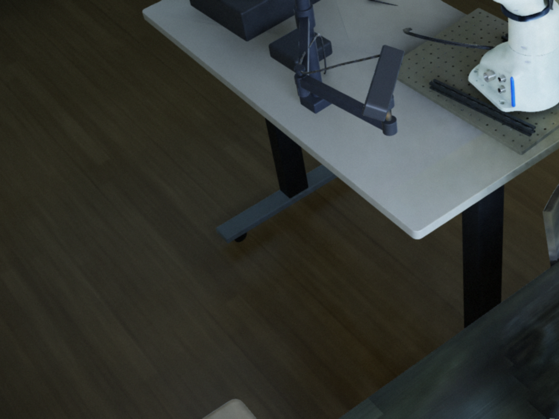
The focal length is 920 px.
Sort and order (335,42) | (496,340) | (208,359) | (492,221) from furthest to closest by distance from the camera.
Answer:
(208,359), (335,42), (492,221), (496,340)

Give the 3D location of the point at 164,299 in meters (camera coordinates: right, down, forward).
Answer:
(-0.368, 0.287, 2.940)

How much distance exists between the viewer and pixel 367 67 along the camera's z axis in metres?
2.29

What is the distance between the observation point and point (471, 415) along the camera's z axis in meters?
1.61

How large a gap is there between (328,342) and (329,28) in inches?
36.18

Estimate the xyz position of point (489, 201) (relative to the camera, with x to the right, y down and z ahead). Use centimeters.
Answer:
(47.7, -1.7, 207.4)

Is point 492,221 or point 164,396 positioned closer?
point 492,221

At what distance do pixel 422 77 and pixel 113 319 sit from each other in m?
1.30

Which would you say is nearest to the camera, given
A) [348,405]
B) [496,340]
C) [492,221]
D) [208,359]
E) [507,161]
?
[496,340]

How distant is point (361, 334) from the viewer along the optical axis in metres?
2.72

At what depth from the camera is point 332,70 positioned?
230.4 cm

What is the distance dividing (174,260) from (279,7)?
3.250ft

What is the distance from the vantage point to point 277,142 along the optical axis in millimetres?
2898

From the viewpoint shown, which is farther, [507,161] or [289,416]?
[289,416]

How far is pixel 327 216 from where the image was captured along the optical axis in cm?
308.9

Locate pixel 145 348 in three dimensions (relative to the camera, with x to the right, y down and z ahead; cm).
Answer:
(-40.8, 42.3, 281.2)

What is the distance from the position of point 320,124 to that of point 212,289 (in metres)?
0.95

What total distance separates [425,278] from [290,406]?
1.952 ft

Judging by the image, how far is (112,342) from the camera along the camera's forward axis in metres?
2.85

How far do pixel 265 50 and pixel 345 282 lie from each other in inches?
32.68

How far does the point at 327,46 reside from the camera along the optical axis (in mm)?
2327

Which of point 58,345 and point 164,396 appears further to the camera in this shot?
point 58,345

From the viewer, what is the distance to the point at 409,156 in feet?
6.69
